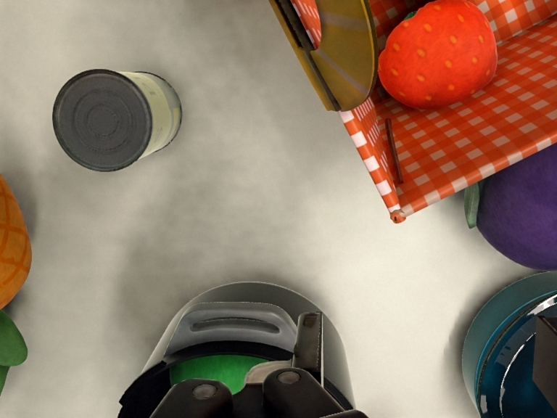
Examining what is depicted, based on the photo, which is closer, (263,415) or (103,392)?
(263,415)

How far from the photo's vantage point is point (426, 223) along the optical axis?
299 millimetres

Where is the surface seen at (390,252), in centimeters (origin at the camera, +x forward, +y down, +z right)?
(30.3, 2.5, 6.4)

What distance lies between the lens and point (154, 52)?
0.918 feet

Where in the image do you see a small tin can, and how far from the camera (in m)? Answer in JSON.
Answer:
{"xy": [86, 107], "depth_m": 0.227}

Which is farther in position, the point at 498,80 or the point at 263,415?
the point at 498,80

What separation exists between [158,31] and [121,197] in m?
0.093

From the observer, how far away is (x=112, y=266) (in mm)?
309

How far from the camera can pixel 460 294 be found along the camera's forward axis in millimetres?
309

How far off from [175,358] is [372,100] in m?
0.156

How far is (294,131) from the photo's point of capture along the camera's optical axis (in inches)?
11.35

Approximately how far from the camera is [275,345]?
22.6 centimetres

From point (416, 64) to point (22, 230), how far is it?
0.203m

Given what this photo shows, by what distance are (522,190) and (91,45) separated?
22.6 centimetres

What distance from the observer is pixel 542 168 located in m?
0.229

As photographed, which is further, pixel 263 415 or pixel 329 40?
pixel 329 40

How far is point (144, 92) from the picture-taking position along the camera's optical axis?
0.754 ft

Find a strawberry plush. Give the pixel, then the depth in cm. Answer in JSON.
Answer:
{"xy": [420, 62], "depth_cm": 22.5}

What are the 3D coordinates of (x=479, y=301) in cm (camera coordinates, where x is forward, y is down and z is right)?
(30.9, 5.4, 11.7)
